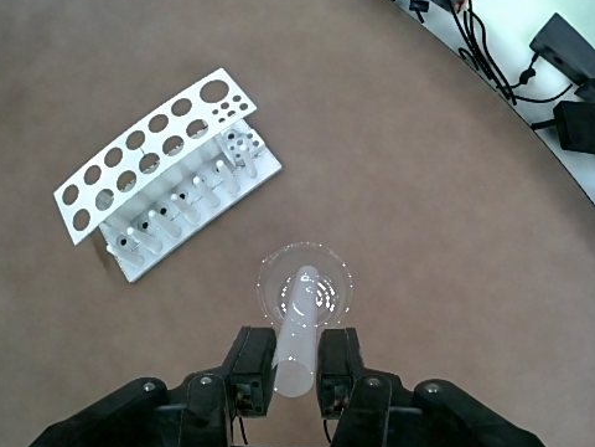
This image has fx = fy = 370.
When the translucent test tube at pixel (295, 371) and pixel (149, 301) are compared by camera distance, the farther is pixel (149, 301).
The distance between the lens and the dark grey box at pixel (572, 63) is 44.0cm.
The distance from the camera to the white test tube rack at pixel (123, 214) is 40.6cm.
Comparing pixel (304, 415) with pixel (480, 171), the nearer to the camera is pixel (304, 415).
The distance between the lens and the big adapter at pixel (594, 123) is 40.7cm.
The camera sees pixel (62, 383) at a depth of 37.8cm.
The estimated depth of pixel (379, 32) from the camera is 49.4cm.
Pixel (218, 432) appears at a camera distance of 7.9cm.
